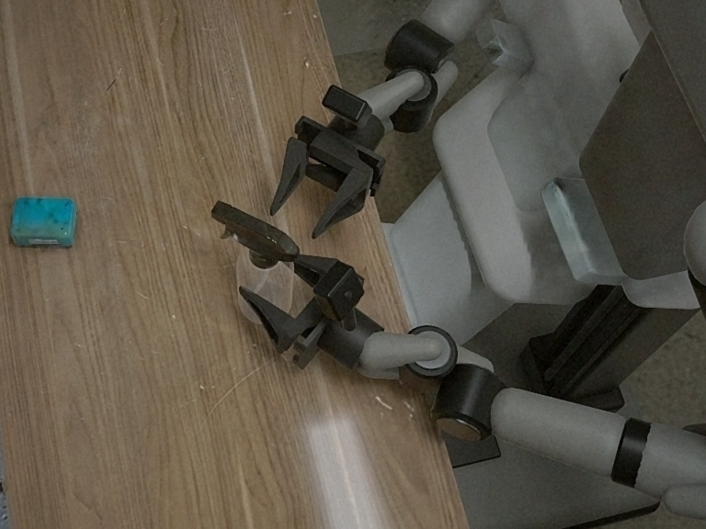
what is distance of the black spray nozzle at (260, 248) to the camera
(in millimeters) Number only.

951

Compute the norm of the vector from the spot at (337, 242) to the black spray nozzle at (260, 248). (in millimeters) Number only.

203

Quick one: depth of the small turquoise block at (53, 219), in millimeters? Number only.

1088

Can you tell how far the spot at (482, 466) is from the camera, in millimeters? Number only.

1739

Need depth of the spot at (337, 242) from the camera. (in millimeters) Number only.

1141

